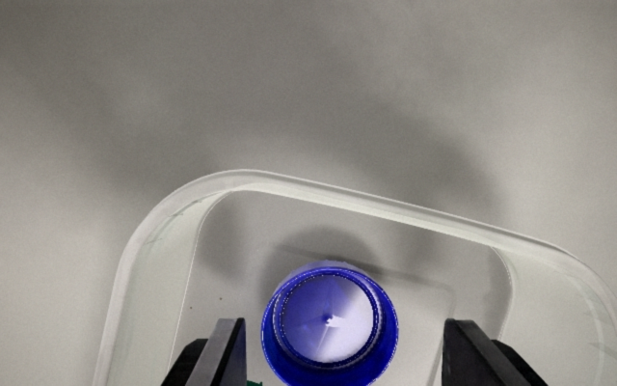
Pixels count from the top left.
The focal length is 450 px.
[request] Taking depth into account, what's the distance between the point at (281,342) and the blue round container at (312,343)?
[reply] 0.4 in
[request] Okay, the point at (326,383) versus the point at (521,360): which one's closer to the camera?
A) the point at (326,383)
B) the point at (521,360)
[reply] B) the point at (521,360)
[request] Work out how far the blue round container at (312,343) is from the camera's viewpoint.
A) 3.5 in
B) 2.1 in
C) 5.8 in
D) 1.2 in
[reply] C) 5.8 in
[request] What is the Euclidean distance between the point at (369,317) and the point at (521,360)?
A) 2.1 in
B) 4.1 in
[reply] A) 2.1 in
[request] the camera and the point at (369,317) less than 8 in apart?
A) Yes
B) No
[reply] A) Yes
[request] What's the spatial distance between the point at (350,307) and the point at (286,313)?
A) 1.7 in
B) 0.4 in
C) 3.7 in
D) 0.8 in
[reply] D) 0.8 in
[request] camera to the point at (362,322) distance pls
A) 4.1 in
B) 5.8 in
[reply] B) 5.8 in
